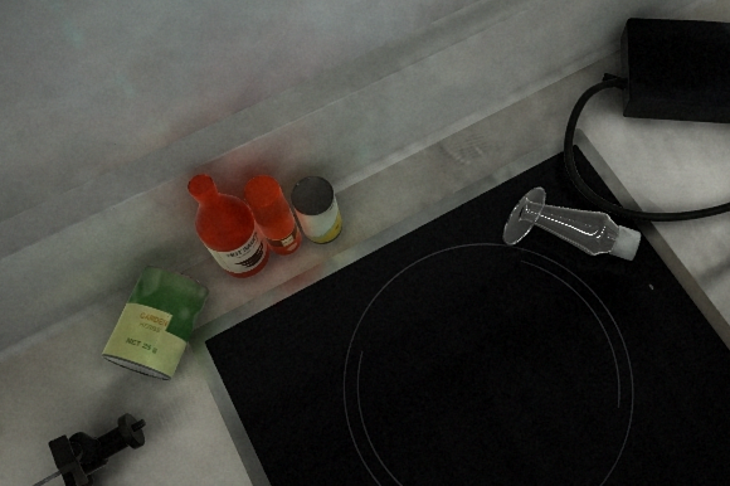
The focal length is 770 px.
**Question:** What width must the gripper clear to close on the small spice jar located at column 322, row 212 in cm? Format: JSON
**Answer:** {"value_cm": 2.5}

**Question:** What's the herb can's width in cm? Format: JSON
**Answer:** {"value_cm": 4.1}

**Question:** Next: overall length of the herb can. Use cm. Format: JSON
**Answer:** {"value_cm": 6.6}

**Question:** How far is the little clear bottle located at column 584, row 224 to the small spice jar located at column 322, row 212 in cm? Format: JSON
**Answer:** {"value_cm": 16.5}

